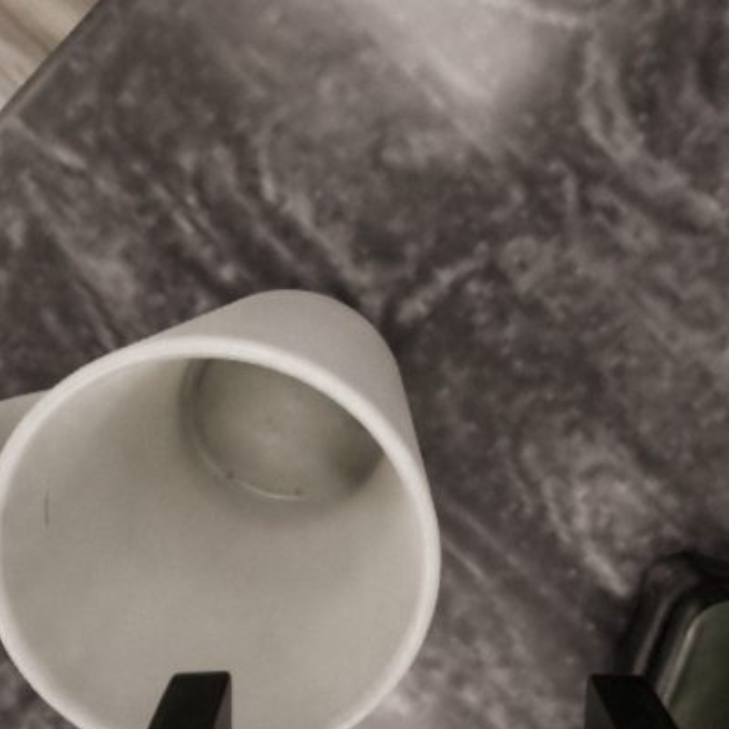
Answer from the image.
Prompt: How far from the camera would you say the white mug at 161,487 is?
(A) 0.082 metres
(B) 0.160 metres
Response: (B) 0.160 metres

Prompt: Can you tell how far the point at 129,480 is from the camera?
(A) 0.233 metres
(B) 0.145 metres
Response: (B) 0.145 metres

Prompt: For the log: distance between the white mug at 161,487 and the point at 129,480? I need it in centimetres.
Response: 1.6 centimetres

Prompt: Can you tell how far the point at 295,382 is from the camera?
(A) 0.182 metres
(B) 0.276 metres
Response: (A) 0.182 metres

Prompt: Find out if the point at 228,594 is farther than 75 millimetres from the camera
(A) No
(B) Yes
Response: (B) Yes

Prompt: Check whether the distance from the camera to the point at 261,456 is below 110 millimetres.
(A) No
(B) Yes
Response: (A) No

